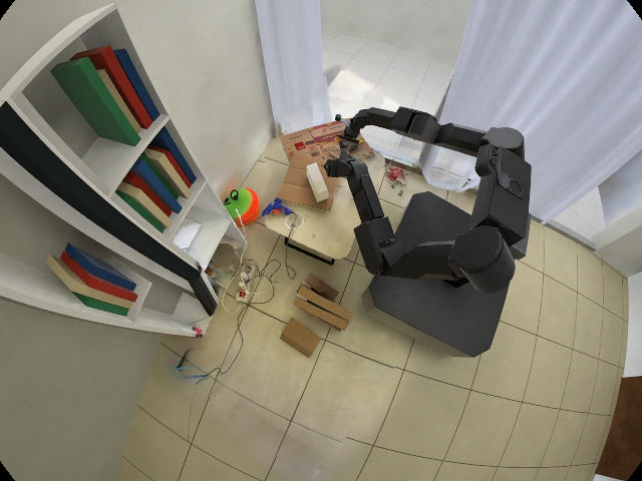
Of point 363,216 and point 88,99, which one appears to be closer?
point 88,99

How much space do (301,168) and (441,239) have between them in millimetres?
712

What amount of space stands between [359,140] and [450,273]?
2.992 feet

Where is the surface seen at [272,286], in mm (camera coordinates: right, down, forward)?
(-231, 217, 1251)

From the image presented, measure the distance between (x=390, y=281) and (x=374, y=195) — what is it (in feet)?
1.193

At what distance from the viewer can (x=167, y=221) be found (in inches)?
27.71

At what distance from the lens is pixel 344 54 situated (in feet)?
7.869

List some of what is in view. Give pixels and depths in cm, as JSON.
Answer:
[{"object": "white foam block", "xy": [314, 171], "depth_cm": 112.3}, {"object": "white power strip", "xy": [250, 270], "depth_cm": 125.1}, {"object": "short brown cardboard block", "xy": [291, 333], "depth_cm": 113.1}, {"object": "cylinder tub", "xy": [222, 254], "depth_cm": 120.5}, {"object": "long brown cardboard container", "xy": [310, 306], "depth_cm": 109.2}]

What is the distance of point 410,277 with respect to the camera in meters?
0.712

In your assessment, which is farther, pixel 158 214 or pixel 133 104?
pixel 158 214

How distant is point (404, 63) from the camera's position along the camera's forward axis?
2378mm

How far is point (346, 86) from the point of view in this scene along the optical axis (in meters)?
2.161

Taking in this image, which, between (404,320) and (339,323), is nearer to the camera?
(404,320)

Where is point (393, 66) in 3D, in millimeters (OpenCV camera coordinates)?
(763, -1826, 2338)

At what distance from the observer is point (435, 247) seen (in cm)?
63.2

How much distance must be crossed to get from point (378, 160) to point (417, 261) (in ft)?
2.393

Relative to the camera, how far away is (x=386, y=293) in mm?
1003

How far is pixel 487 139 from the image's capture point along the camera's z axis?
25.96 inches
